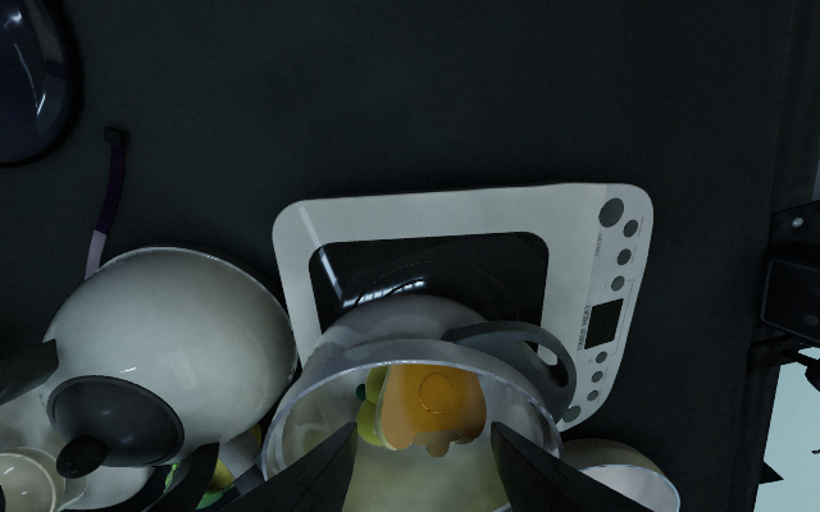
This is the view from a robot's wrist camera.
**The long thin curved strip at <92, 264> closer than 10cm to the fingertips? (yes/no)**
no

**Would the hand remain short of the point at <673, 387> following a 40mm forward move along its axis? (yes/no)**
yes

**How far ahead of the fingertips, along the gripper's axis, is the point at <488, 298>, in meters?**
The point at <488, 298> is 0.029m ahead.

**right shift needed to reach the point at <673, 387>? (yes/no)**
yes

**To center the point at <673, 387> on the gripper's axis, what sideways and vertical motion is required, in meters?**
The gripper should go 0.180m right and 0.034m down.

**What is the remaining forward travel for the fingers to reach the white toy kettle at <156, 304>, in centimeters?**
1.7cm from the fingertips.

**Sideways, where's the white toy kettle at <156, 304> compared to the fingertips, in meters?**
It's 0.122m left.

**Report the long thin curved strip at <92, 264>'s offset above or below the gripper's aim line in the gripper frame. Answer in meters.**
Go 0.060m up.

